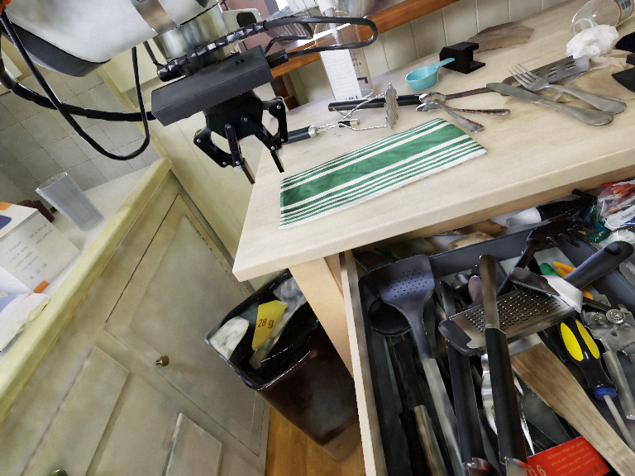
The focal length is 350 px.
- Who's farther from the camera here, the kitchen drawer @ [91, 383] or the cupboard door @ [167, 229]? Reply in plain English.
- The cupboard door is more distant.
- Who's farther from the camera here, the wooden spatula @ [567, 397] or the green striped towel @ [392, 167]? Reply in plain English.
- The green striped towel is more distant.
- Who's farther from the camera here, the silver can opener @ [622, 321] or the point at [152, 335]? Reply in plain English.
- The point at [152, 335] is more distant.
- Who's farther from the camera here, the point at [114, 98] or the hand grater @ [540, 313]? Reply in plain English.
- The point at [114, 98] is more distant.
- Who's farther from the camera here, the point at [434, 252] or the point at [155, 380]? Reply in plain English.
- The point at [155, 380] is more distant.
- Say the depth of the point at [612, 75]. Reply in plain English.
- Roughly 51.6 cm.
